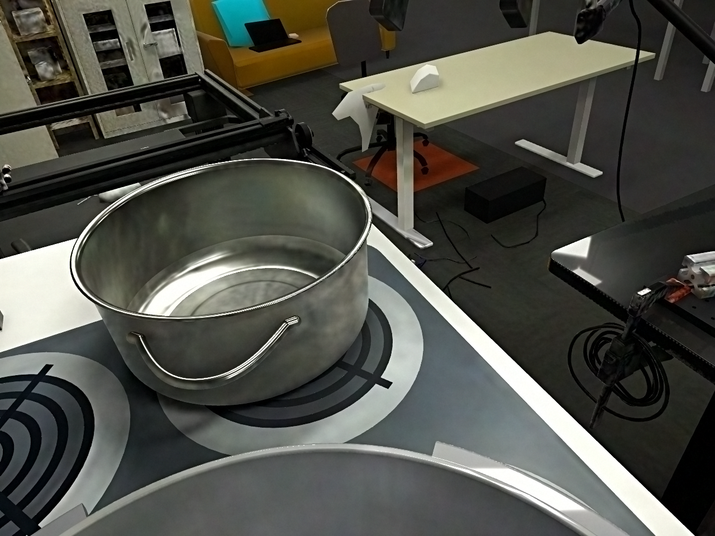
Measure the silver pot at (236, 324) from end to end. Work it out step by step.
Physical size ~ 10.9 cm
Edges: (73, 281), (368, 281)
Apparent size = 368 - 73 = 295 px
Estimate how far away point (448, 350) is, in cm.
22.7
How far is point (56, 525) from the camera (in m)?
0.084
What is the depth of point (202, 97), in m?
0.734
